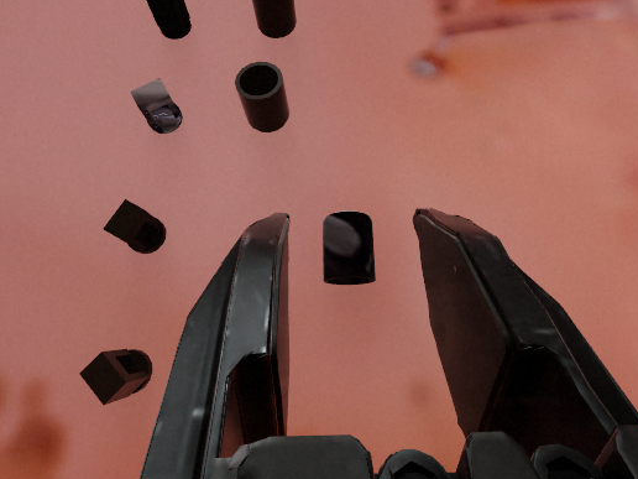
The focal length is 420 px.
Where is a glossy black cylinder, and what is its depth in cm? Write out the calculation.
Position in the image: (344, 269)
Endpoints: (323, 247), (373, 247)
Size in pixels = 373 - 323 = 50 px
Actual size ≈ 1.4 cm
Distance = focal length * actual size / size in pixels = 420 * 1.4 / 50 = 11.8 cm
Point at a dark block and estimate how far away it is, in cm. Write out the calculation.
Position in the image: (134, 225)
Endpoints: (127, 244), (149, 212)
Size in pixels = sqrt((149 - 127)^2 + (244 - 212)^2) = 39 px
Actual size ≈ 1.0 cm
Distance = focal length * actual size / size in pixels = 420 * 1.0 / 39 = 10.8 cm
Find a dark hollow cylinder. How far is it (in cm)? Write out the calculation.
Position in the image: (259, 98)
Endpoints: (254, 63), (271, 132)
Size in pixels = sqrt((271 - 254)^2 + (132 - 63)^2) = 71 px
Actual size ≈ 2.2 cm
Distance = focal length * actual size / size in pixels = 420 * 2.2 / 71 = 13.0 cm
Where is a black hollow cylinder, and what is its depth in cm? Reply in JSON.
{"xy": [282, 22], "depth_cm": 15.0}
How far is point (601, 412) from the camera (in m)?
0.048
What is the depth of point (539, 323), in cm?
5.9
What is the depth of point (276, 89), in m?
0.126
